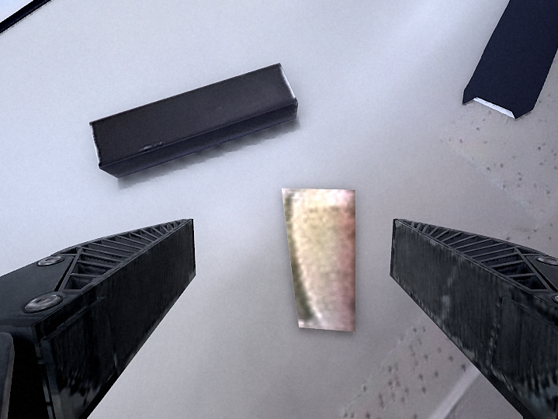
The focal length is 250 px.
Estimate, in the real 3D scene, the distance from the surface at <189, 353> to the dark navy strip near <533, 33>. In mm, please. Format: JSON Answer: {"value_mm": 408}
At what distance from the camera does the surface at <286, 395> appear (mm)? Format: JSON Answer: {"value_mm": 172}
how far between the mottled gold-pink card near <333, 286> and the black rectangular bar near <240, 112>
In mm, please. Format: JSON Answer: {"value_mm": 148}
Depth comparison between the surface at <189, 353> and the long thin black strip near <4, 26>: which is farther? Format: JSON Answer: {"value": "long thin black strip near <4, 26>"}
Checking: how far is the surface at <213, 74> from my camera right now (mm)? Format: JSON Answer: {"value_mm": 227}
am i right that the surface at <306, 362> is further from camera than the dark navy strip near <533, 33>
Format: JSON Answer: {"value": false}
